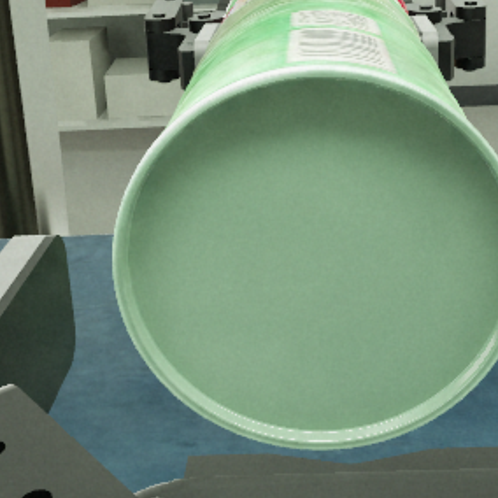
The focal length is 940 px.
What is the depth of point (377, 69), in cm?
15.4
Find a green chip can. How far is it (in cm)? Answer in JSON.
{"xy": [362, 314], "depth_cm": 16.1}
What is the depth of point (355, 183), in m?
0.154
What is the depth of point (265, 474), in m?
0.086
